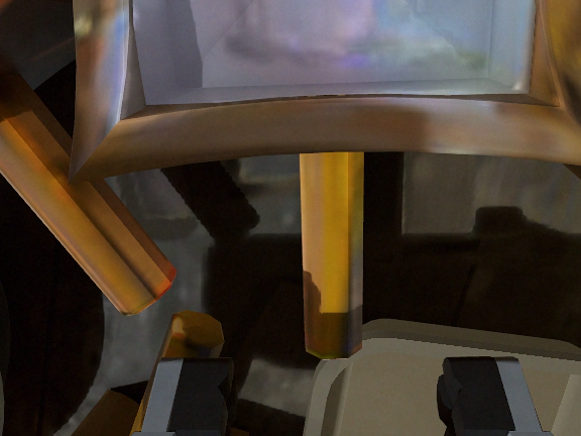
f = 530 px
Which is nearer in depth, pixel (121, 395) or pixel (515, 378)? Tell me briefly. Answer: Of pixel (121, 395) and pixel (515, 378), the camera is closer to pixel (515, 378).
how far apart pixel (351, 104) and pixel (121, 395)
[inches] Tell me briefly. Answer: The straight-line distance between pixel (351, 104) and pixel (121, 395) is 7.9 inches.
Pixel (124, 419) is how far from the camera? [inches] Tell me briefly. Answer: Looking through the camera, pixel (124, 419) is about 9.1 inches away.
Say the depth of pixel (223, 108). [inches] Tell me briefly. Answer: Pixel (223, 108) has a depth from the camera of 3.7 inches.
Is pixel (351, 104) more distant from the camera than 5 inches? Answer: no
